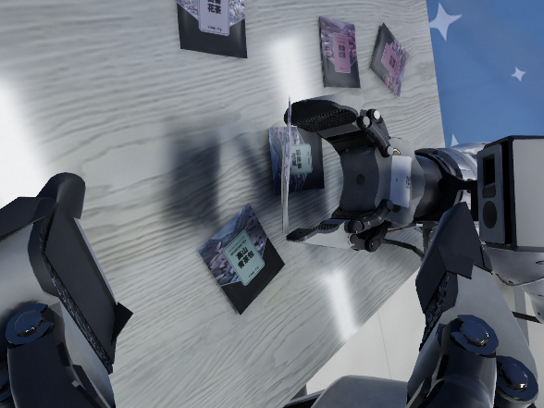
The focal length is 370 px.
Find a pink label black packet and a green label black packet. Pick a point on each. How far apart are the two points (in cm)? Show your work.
Pink label black packet: pixel (340, 33), depth: about 49.4 cm
Green label black packet: pixel (237, 249), depth: about 38.7 cm
Gap in the image plane: about 30.2 cm
Depth gap = 49.4 - 38.7 = 10.7 cm
Total distance = sqrt(gap in the image plane^2 + depth gap^2) = sqrt(30.2^2 + 10.7^2) = 32.0 cm
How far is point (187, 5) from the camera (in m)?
0.35
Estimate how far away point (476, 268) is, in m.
0.10
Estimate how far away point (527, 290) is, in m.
0.47
